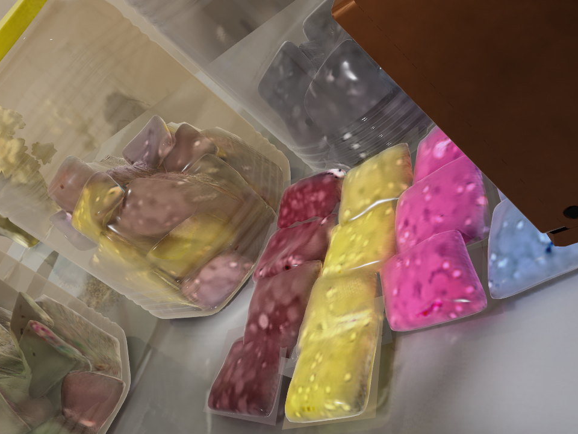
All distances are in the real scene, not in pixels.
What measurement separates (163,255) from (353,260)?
0.429 ft

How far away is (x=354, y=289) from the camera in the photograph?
0.34m

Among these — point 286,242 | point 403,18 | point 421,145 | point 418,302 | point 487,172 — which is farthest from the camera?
point 286,242

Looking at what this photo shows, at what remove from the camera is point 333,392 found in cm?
30.7

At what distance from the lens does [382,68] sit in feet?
0.48

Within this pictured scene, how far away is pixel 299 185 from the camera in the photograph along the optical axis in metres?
0.43

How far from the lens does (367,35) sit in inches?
5.51

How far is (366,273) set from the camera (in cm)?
34.5

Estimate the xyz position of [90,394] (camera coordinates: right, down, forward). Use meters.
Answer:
(-0.126, 0.113, 0.459)

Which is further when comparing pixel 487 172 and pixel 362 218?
pixel 362 218

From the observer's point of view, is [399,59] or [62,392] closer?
[399,59]

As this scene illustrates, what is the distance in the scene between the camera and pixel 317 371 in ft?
1.06

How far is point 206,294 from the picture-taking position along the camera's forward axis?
44.5 cm

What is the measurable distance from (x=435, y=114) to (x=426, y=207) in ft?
0.61

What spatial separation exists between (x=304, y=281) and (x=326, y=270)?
16 millimetres

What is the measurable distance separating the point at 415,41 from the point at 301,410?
21.6 centimetres

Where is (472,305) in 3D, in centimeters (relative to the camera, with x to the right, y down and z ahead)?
(7.3, 3.5, 29.3)

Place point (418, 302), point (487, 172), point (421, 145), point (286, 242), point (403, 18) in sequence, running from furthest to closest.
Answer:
1. point (286, 242)
2. point (421, 145)
3. point (418, 302)
4. point (487, 172)
5. point (403, 18)

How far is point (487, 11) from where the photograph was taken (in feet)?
0.43

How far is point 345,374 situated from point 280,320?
0.07 m

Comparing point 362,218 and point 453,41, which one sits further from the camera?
point 362,218

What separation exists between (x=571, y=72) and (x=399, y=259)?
0.659 feet

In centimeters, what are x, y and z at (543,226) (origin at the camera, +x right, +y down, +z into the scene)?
(5.9, 0.2, 17.0)
